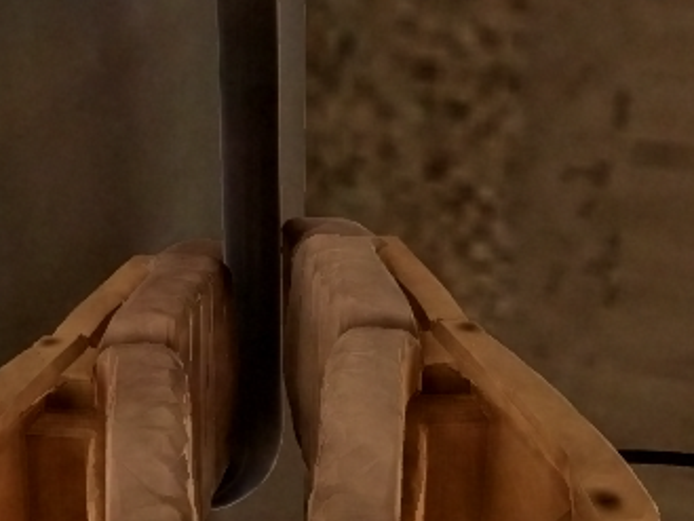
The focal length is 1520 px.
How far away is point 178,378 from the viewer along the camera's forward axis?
0.539ft

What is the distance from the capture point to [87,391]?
0.176 m

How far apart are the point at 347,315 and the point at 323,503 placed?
0.140ft

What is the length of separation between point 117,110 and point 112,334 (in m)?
0.052

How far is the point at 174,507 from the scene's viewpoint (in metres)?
0.140

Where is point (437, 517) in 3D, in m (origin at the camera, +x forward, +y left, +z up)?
(0.180, -0.011, -0.030)

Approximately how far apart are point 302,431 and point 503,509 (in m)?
0.041

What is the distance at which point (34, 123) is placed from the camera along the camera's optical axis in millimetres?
196

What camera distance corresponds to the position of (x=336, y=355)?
0.166 metres

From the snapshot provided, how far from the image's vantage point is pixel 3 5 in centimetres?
18.4

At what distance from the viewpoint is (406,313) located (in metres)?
0.180

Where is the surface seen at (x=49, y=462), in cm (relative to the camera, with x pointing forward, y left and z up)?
(17.5, 3.4, -2.3)

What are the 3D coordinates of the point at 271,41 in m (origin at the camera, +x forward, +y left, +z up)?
(0.187, 0.009, 0.027)

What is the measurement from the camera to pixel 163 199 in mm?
243

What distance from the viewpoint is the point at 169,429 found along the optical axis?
0.497 feet
